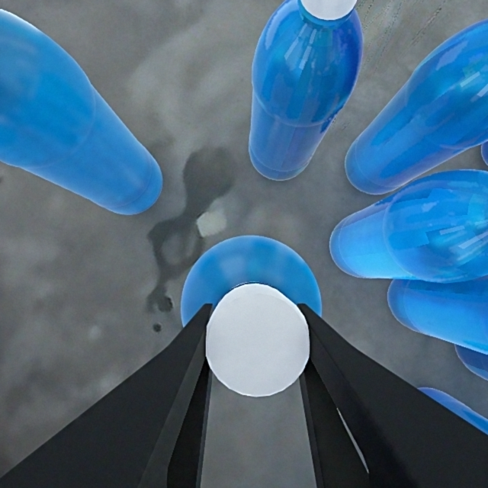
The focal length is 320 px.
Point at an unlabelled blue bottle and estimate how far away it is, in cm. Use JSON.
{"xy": [303, 88], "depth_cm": 20.1}
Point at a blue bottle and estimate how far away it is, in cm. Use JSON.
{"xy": [46, 138], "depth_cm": 17.4}
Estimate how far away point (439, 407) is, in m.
0.054
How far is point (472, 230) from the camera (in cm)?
17.0
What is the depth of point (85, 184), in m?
0.241
